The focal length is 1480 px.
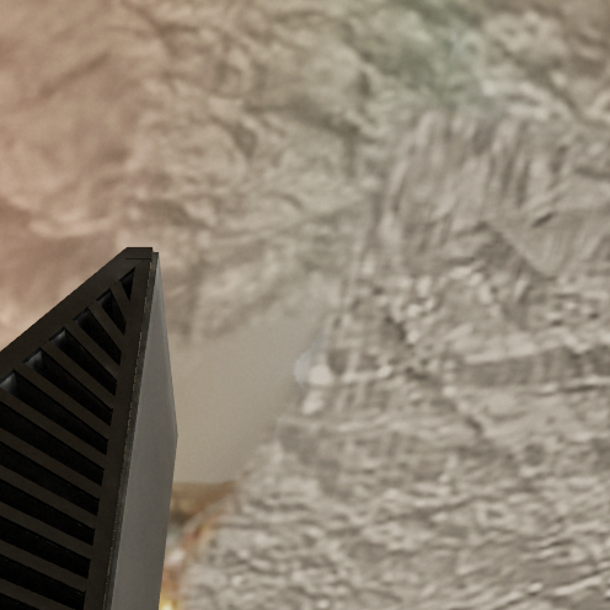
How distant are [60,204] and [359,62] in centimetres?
4.8

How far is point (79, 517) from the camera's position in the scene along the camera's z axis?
0.396ft

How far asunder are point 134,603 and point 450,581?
0.13m

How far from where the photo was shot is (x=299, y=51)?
0.21m

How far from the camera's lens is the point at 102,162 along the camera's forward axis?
21.3cm

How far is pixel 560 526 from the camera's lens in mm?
253

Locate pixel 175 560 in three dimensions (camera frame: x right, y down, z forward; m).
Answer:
(-0.021, 0.042, 0.247)

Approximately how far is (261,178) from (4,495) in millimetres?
100

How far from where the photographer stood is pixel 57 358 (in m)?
0.14

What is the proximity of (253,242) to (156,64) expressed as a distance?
0.104 feet

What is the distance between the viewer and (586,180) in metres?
0.22

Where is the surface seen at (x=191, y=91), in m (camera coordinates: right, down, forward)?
(-0.016, -0.030, 0.210)

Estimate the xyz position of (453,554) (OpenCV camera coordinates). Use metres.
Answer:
(0.025, 0.042, 0.252)

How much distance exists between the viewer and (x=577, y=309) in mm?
235

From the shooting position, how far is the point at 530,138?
220mm

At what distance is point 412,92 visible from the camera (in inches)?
8.44

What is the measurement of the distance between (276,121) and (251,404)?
0.05 m
